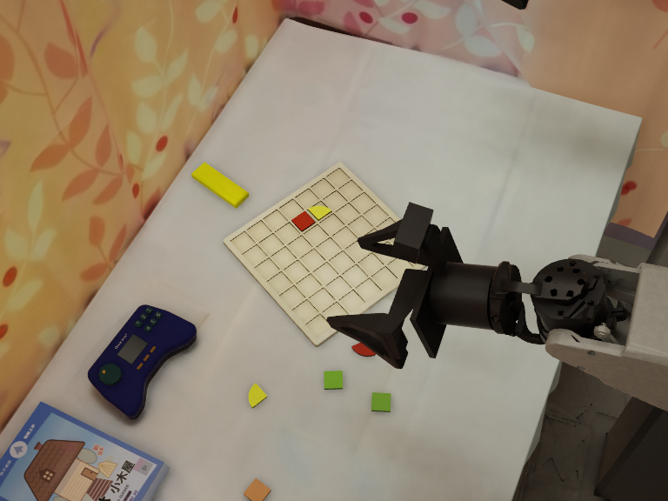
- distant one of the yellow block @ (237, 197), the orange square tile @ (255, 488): yellow block
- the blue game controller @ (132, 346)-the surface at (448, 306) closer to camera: surface at (448, 306)
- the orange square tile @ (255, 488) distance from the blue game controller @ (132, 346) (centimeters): 25
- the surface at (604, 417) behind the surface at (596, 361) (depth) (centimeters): 95
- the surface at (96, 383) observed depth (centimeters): 119
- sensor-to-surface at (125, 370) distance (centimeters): 120
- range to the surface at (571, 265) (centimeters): 79
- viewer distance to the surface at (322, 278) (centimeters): 130
